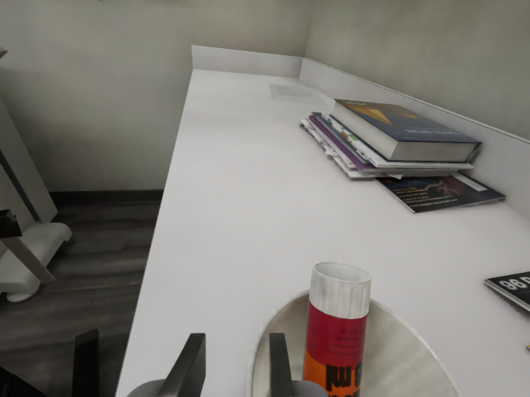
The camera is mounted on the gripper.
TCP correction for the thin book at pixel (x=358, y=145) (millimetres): 195 right, 176 up
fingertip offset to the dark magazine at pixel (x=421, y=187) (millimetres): 296 right, 91 up, 313 forward
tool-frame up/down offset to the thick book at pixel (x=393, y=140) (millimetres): 171 up
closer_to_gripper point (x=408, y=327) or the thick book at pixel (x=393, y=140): point (x=408, y=327)
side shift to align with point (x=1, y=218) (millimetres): 334 left
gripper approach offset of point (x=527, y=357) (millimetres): 94
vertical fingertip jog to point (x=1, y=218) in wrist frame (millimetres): 45 up
